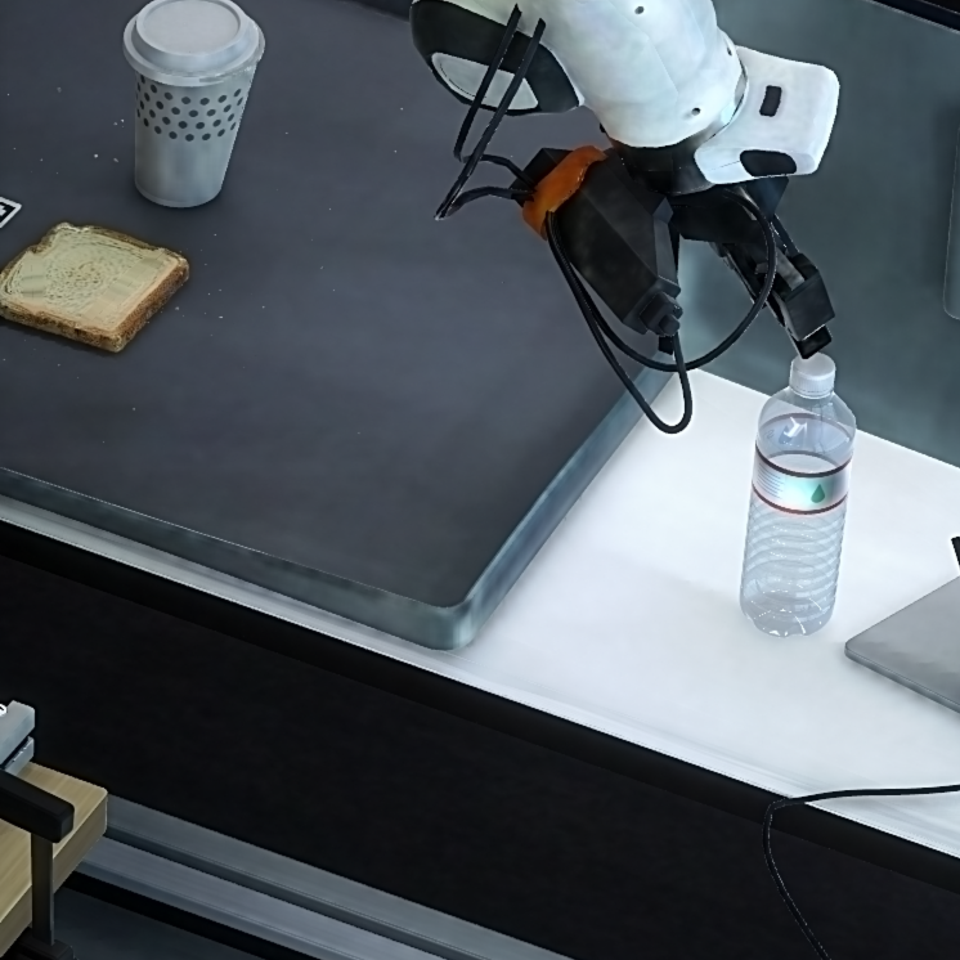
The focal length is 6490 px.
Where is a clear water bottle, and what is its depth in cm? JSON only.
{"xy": [812, 525], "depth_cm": 390.9}
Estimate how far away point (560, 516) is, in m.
4.034
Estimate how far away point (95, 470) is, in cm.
403.2
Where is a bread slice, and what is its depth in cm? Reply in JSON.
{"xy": [173, 265], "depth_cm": 418.9}
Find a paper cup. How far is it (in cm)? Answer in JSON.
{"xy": [188, 146], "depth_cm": 421.8}
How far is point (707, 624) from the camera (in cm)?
397.4
